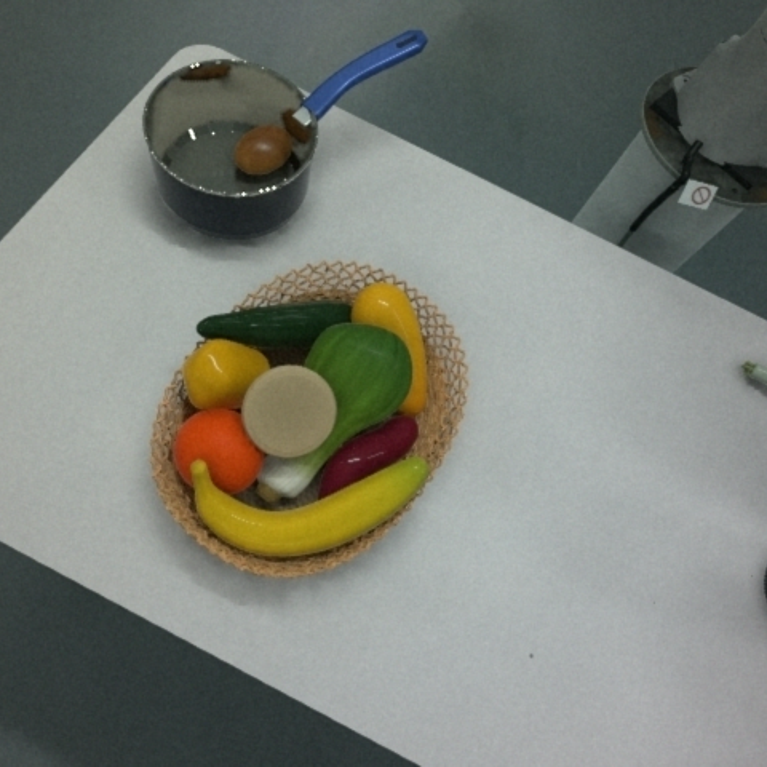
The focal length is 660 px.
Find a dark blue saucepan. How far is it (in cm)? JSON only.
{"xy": [216, 101], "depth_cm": 71.9}
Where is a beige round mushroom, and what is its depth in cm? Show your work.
Pixel: (275, 422)
Opposite edges: (241, 412), (337, 412)
Size in pixels = 337 - 241 = 96 px
True size ≈ 7.9 cm
Depth = focal length × true size / size in pixels = 660 × 7.9 / 96 = 54.3 cm
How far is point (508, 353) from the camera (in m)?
0.701
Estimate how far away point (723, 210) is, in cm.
91.4
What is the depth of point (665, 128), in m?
0.889
